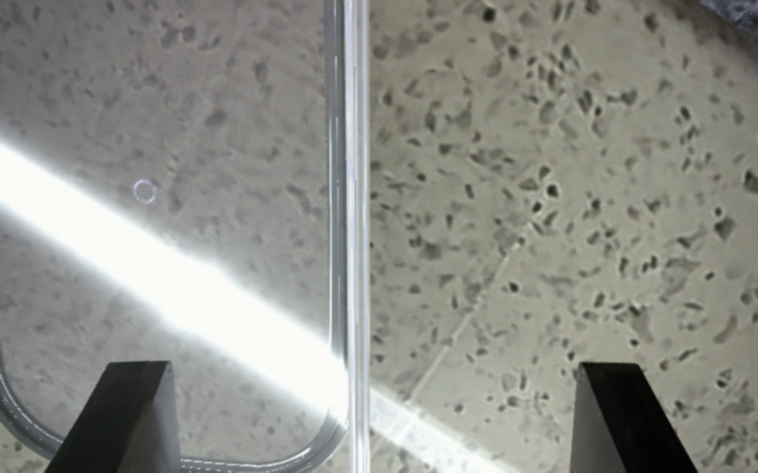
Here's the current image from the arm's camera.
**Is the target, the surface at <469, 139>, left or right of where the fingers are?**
right

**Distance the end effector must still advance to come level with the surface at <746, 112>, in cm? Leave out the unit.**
8.4

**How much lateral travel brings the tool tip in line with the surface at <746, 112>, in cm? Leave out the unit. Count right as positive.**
7.8

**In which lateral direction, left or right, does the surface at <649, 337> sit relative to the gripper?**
right

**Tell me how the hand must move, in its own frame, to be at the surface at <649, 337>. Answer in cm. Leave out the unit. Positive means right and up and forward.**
(6.4, -3.1, 8.6)

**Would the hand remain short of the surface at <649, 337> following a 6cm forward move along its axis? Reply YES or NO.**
YES.

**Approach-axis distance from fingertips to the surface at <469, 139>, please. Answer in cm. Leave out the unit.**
9.4

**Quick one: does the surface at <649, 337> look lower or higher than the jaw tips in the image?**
Higher.

